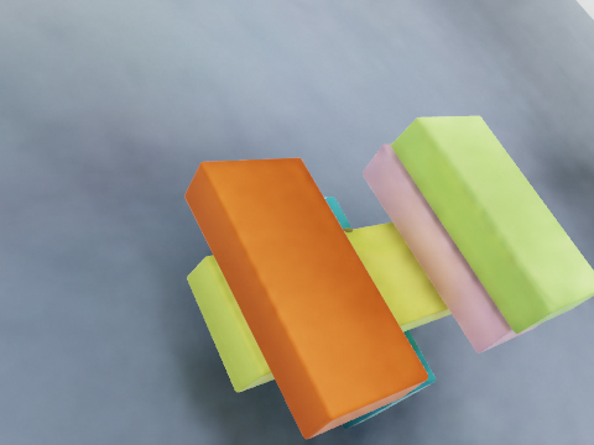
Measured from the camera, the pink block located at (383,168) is 17.8 cm away.
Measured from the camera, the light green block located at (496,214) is 16.1 cm away.
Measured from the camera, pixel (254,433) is 16.6 cm away.
